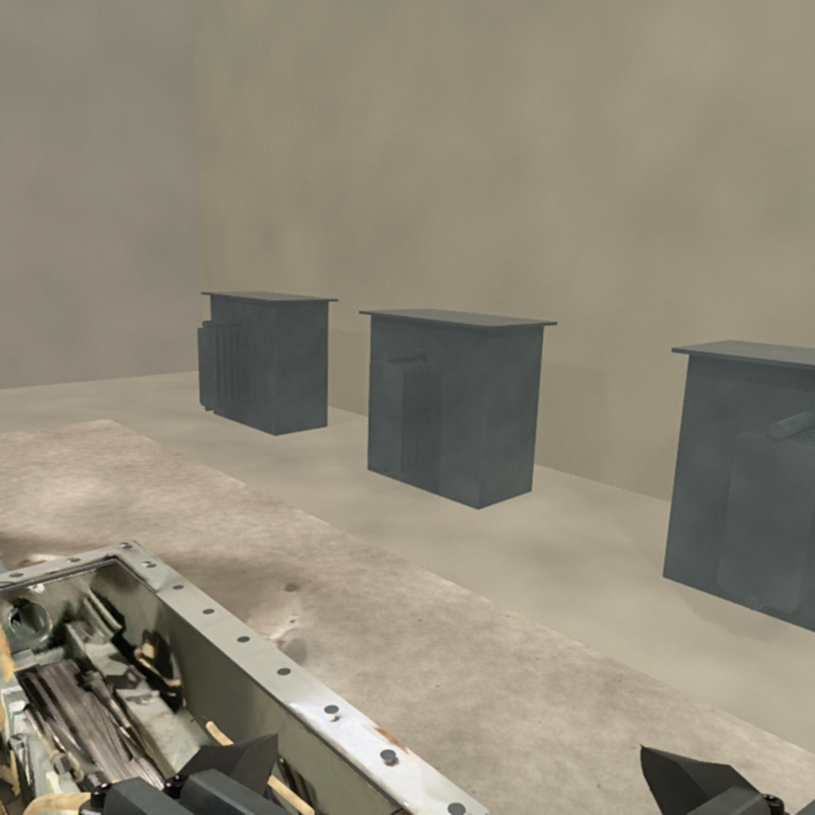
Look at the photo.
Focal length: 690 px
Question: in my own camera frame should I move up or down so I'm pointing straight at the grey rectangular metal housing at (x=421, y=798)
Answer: down

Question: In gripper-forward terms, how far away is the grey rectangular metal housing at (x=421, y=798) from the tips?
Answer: 37.7cm

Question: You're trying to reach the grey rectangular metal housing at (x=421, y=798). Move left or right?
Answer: left

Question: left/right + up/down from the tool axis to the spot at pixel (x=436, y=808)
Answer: 0.3cm to the left, 16.8cm down

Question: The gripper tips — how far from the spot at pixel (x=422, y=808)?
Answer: 40.4cm

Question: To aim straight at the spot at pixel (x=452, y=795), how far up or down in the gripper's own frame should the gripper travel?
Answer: 16.3cm down

